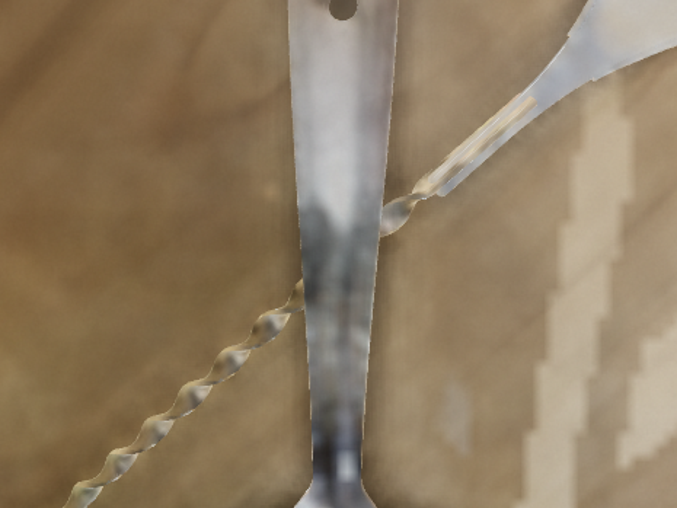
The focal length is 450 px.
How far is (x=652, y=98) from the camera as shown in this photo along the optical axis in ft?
0.27

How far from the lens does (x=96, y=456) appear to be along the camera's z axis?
0.08 m

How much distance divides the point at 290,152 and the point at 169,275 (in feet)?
0.10

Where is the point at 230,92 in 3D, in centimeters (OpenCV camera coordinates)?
(-1.8, -2.5, 8.4)

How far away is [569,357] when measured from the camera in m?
0.08

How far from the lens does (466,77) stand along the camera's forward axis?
0.271ft

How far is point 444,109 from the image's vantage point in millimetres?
83

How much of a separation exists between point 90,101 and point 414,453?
0.09 m

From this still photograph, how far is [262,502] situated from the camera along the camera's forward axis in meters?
0.08

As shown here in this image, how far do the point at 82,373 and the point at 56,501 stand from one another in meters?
0.03

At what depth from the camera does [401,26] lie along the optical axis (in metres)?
0.08

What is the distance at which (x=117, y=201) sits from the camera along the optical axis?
84mm

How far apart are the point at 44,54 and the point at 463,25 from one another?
71 millimetres

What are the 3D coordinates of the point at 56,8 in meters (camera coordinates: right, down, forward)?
(-0.046, -0.038, 0.086)

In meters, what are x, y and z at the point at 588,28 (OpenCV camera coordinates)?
(0.040, -0.033, 0.077)

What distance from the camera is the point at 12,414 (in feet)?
0.28
